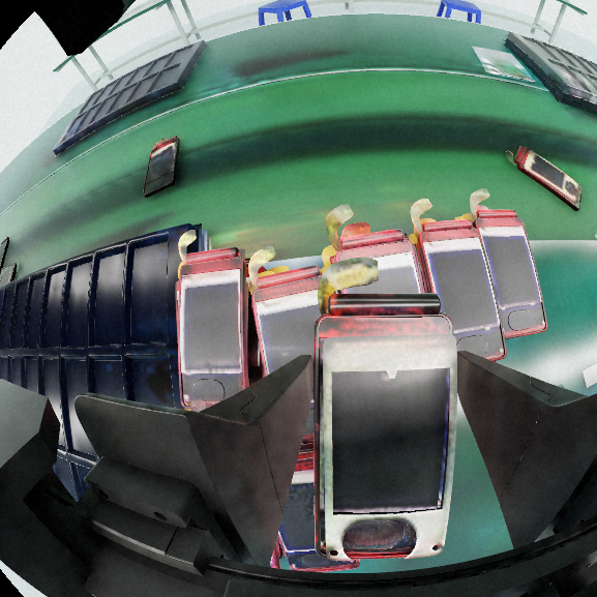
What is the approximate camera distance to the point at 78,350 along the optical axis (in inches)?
10.44

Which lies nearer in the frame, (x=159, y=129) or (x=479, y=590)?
(x=479, y=590)

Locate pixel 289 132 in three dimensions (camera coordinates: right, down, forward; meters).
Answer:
(-0.018, -0.228, 0.357)

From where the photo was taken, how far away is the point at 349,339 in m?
0.10

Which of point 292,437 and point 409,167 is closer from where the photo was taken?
point 292,437

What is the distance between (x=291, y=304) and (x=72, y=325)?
300 millimetres

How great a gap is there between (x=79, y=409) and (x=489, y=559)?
0.07 meters

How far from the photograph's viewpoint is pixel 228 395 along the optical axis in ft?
0.61

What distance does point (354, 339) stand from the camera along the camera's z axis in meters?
0.10

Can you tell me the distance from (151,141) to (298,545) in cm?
59.0

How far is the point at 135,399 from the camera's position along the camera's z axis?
0.795 feet

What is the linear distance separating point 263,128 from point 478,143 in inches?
11.94

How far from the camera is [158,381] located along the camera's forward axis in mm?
244

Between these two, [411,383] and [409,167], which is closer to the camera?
[411,383]

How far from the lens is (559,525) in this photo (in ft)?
0.10

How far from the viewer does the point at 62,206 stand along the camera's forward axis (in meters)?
0.44

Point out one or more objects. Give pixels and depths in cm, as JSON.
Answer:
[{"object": "phone", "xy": [380, 445], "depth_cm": 9.4}, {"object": "dark tray", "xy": [147, 81], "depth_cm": 51.6}]

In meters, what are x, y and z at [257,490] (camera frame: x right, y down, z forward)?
(-0.010, 0.041, 0.053)
